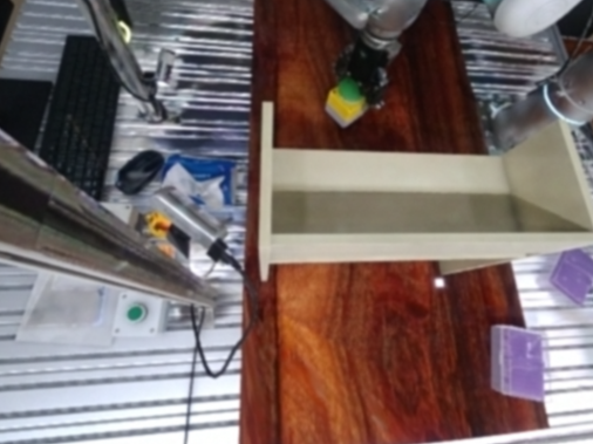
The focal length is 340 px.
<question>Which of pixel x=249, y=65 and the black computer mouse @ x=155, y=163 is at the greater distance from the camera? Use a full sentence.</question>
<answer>Between pixel x=249, y=65 and the black computer mouse @ x=155, y=163, the object deeper in the scene is pixel x=249, y=65.</answer>
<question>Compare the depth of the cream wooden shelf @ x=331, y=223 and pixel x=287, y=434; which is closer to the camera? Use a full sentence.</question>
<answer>Between the cream wooden shelf @ x=331, y=223 and pixel x=287, y=434, the one that comes first in depth is the cream wooden shelf @ x=331, y=223.</answer>
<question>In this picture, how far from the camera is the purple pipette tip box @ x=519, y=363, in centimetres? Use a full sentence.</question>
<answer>The purple pipette tip box @ x=519, y=363 has a depth from the camera of 64.7 cm.</answer>
